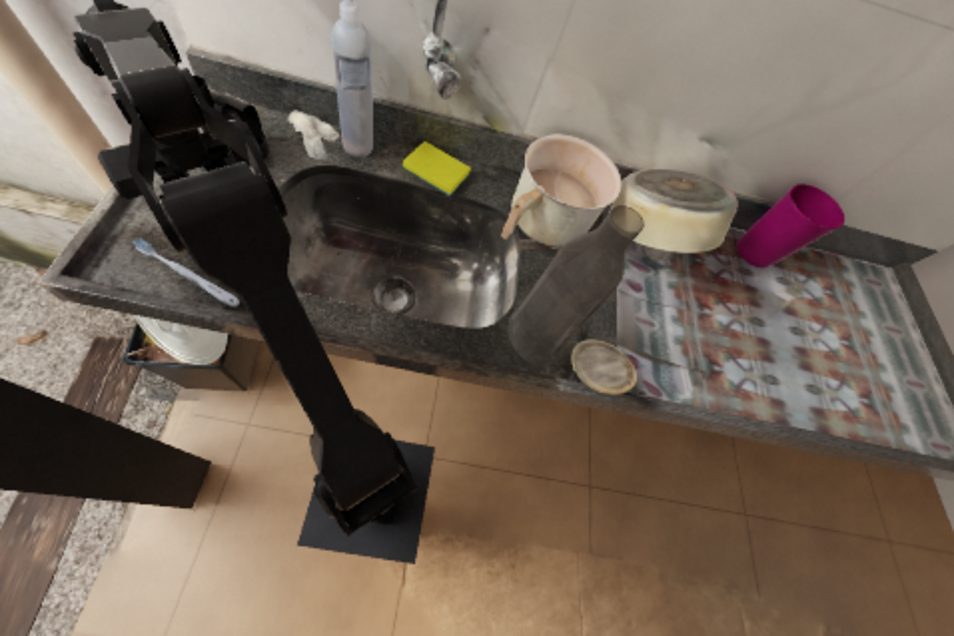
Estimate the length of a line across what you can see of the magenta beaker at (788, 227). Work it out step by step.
Real size ≈ 9.5 cm
Edges: (774, 203), (800, 248)
Size in pixels = √((800 − 774)² + (248 − 203)²) = 52 px
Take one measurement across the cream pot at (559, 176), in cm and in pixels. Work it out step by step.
Real size ≈ 19.2 cm
Edges: (551, 245), (582, 139)
Size in pixels = √((582 − 551)² + (245 − 139)²) = 110 px
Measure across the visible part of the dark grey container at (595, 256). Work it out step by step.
Real size ≈ 7.7 cm
Edges: (551, 261), (602, 303)
Size in pixels = √((602 − 551)² + (303 − 261)²) = 66 px
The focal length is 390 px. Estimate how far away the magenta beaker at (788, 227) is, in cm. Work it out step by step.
Distance = focal length × real size ÷ size in pixels = 390 × 9.5 ÷ 52 = 71.2 cm
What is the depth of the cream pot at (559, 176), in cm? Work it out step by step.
Distance = focal length × real size ÷ size in pixels = 390 × 19.2 ÷ 110 = 68.1 cm
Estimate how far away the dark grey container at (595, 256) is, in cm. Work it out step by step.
Distance = focal length × real size ÷ size in pixels = 390 × 7.7 ÷ 66 = 45.5 cm
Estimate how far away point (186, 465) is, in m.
1.091
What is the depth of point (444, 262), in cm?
87.2
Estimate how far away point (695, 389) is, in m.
0.641
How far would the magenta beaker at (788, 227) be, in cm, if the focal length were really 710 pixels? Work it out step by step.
Distance = focal length × real size ÷ size in pixels = 710 × 9.5 ÷ 52 = 129.7 cm
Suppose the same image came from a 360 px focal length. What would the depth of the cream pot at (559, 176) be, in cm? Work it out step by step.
Distance = focal length × real size ÷ size in pixels = 360 × 19.2 ÷ 110 = 62.8 cm
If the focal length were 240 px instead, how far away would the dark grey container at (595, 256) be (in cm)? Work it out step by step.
Distance = focal length × real size ÷ size in pixels = 240 × 7.7 ÷ 66 = 28.0 cm
